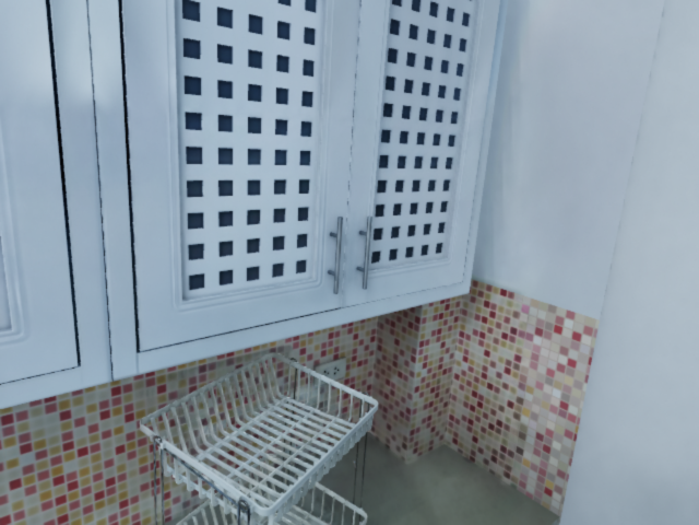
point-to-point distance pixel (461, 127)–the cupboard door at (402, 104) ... 7.8 inches
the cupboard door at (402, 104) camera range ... 38.6 inches
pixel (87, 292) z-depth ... 26.7 inches
